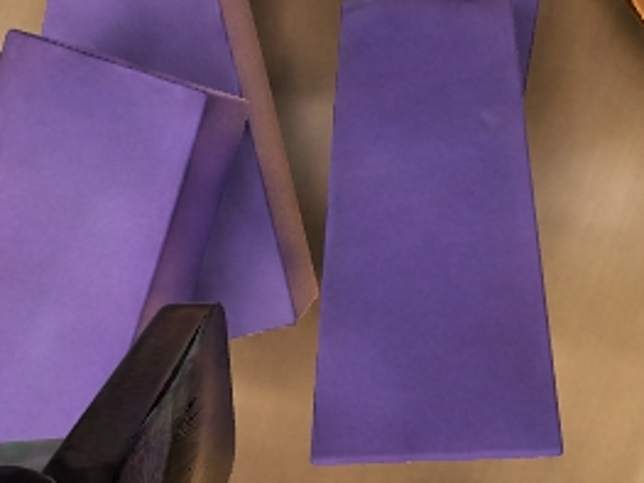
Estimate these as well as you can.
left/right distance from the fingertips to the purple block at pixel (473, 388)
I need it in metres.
Right by 0.003 m.
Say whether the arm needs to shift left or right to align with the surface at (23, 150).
Left.
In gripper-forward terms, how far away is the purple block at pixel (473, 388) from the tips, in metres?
About 0.020 m.
